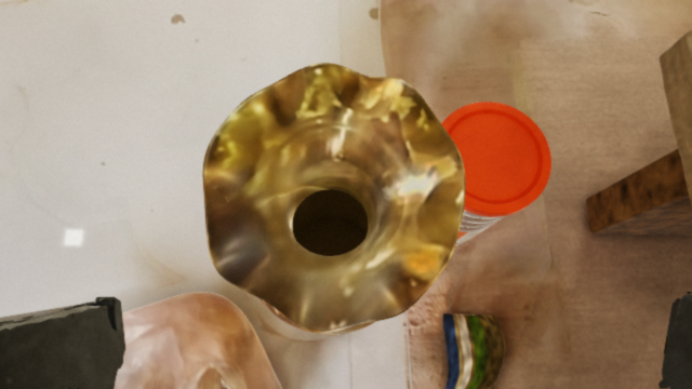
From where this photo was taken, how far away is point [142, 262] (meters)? 0.519
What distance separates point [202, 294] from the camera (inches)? 18.6
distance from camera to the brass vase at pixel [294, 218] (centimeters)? 39.8
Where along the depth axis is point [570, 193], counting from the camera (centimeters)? 54.9
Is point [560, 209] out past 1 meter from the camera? no
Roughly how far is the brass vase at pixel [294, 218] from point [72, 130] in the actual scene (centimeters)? 32.4
